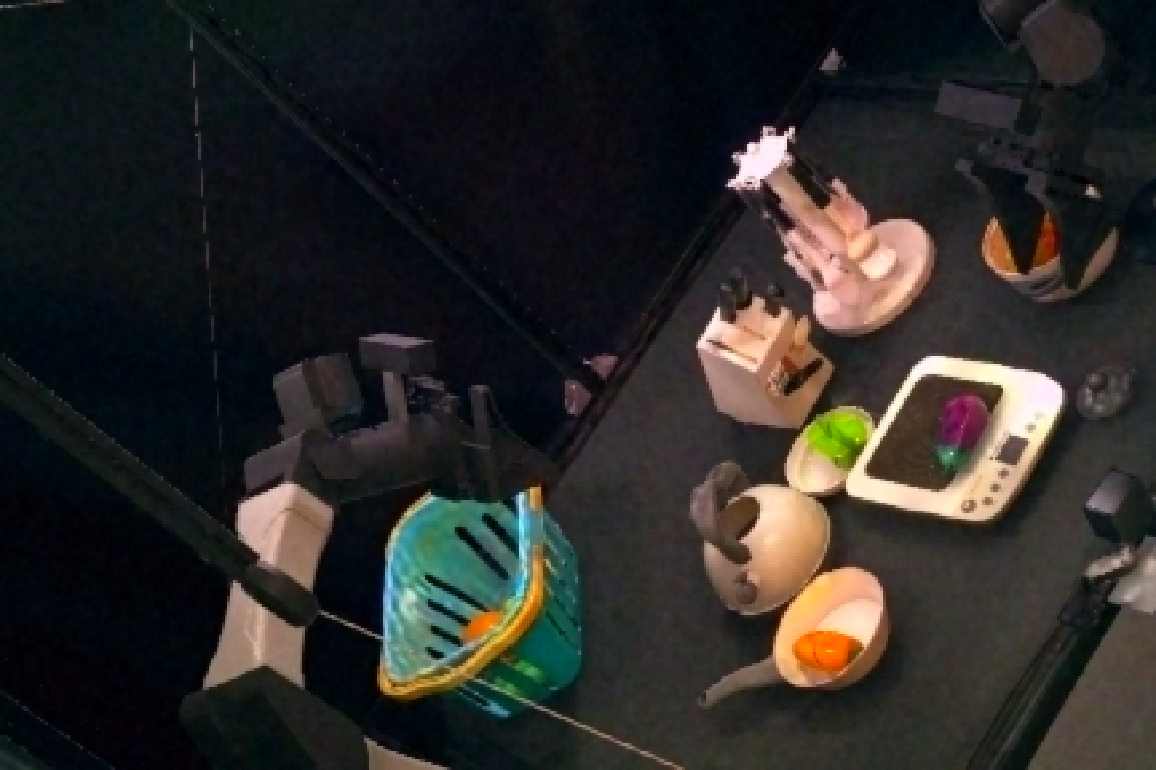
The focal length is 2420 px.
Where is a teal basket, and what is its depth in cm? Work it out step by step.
Pixel: (410, 613)
Edges: (383, 602), (580, 602)
Size in pixels = 580 - 383 = 197 px
True size ≈ 19.3 cm
Depth = focal length × true size / size in pixels = 2420 × 19.3 / 197 = 237.1 cm
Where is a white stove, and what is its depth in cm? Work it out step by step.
Pixel: (991, 479)
Edges: (916, 515), (1001, 366)
Size in pixels = √((1001 - 916)² + (515 - 366)²) = 172 px
True size ≈ 15.9 cm
Depth = focal length × true size / size in pixels = 2420 × 15.9 / 172 = 223.7 cm
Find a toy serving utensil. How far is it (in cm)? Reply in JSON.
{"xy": [838, 287], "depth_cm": 234.2}
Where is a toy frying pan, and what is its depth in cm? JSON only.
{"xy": [841, 592], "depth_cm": 212.0}
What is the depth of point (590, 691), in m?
2.30
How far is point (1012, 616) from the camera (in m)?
2.00
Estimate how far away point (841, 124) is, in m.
2.60
